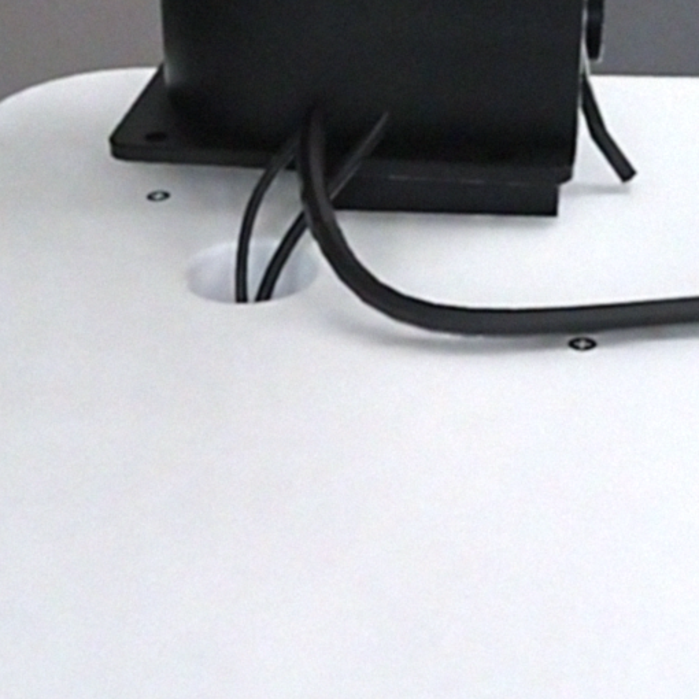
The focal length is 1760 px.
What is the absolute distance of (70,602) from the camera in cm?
25.1

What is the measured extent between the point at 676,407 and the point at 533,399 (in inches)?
0.92

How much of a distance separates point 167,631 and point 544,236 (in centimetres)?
13.3

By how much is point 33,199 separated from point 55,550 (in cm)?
12.6

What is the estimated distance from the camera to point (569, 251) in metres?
0.338

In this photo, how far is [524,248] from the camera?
1.116ft

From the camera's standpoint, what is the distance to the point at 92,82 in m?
0.427

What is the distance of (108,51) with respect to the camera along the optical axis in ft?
2.729

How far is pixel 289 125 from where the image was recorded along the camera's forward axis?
13.79 inches

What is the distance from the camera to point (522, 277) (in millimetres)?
330

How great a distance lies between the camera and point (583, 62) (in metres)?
0.349

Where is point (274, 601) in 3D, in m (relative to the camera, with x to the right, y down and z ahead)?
(-0.010, 0.035, 0.249)

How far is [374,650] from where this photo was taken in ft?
0.783

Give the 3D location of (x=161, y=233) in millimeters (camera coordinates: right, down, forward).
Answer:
(-38, -23, 353)

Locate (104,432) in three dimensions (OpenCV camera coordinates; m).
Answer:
(-0.040, 0.013, 0.289)

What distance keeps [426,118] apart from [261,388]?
0.080 metres

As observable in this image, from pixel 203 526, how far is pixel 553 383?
0.067 meters
